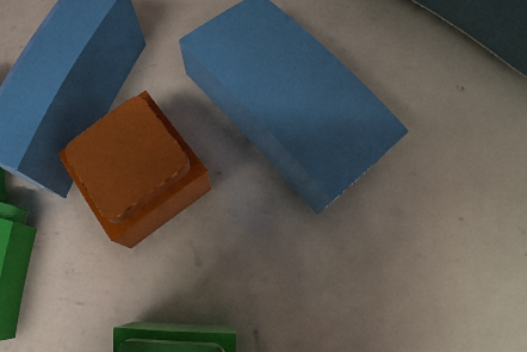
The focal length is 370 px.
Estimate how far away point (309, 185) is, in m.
0.098
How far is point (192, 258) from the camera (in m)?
0.113
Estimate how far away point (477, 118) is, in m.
0.123
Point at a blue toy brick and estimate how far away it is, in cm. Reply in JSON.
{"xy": [279, 69], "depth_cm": 9.8}
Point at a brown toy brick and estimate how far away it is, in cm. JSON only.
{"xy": [138, 190], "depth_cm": 9.1}
